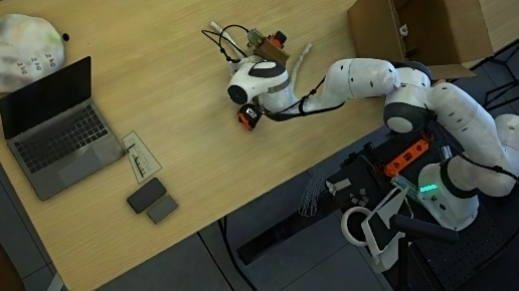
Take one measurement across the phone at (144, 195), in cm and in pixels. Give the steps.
True size ≈ 11.5 cm
Endpoints: (131, 207), (161, 183)
Size in the image = √((161 - 131)² + (207 - 183)²) = 38 px
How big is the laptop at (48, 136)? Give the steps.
True size ≈ 28.8 cm
Endpoints: (12, 154), (100, 112)
Size in the image = √((100 - 12)² + (154 - 112)²) = 98 px
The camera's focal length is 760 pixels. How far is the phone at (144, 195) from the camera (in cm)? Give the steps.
Depth = focal length · true size / size in the image = 760 · 11.5 / 38 = 230.0 cm
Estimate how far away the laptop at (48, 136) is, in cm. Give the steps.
Depth = focal length · true size / size in the image = 760 · 28.8 / 98 = 223.3 cm
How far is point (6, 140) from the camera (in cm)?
219.7
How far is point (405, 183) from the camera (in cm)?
242.7
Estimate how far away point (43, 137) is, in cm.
221.8
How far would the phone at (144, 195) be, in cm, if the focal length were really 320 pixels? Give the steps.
Depth = focal length · true size / size in the image = 320 · 11.5 / 38 = 96.8 cm
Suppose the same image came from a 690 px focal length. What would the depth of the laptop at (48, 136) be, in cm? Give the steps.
Depth = focal length · true size / size in the image = 690 · 28.8 / 98 = 202.8 cm
